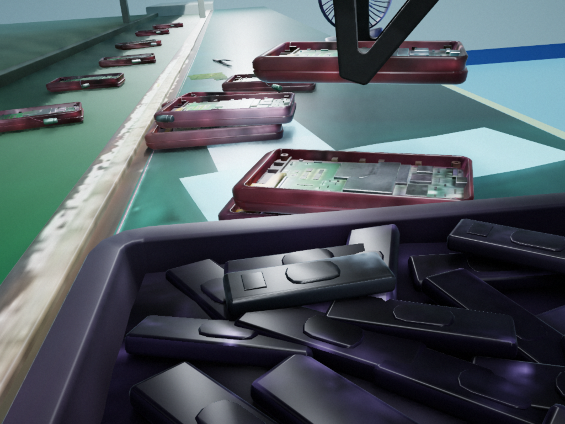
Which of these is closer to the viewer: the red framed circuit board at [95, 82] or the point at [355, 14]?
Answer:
point at [355, 14]
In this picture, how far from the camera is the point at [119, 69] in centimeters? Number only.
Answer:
99.8
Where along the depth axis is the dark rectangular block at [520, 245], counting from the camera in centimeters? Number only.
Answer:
15.2
